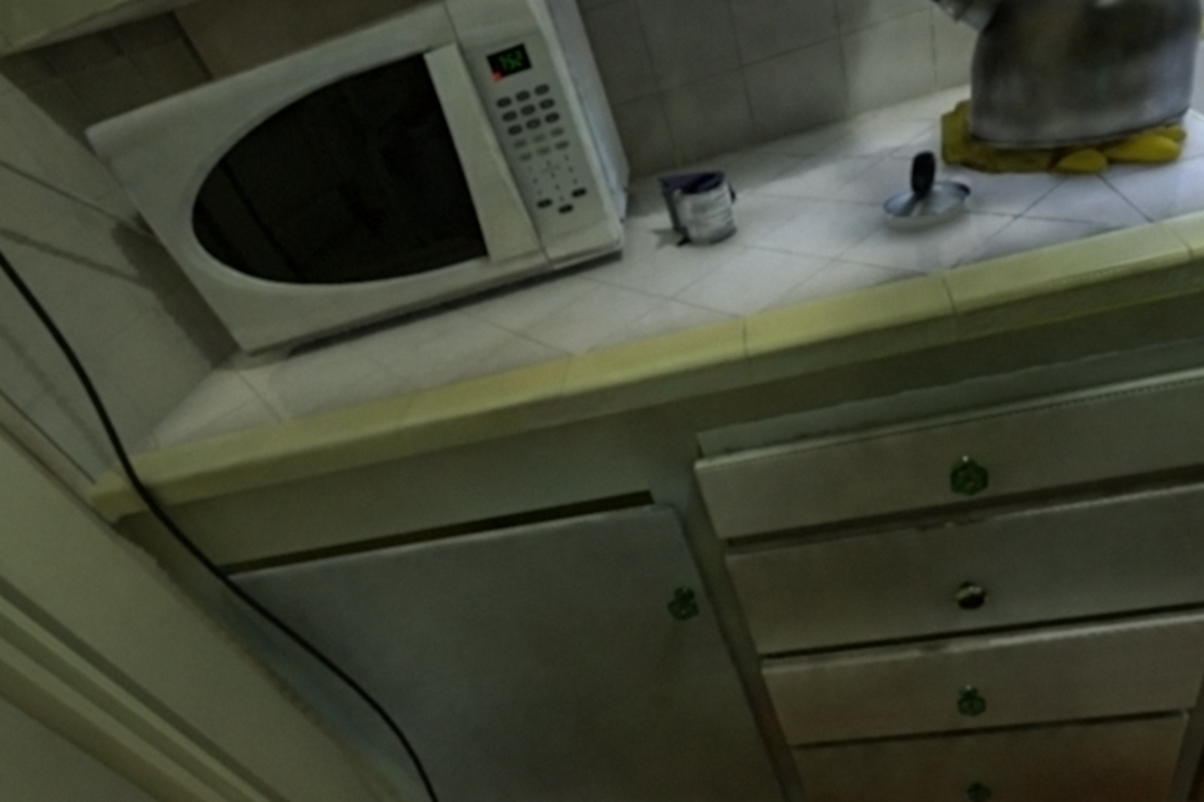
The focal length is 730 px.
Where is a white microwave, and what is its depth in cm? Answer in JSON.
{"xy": [514, 148], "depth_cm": 70.7}
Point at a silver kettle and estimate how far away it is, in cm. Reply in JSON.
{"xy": [1074, 53], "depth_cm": 60.2}
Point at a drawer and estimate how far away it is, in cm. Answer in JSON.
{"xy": [952, 463], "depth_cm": 61.6}
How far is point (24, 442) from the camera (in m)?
0.673
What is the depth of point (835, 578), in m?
0.713
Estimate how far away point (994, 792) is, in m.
0.956
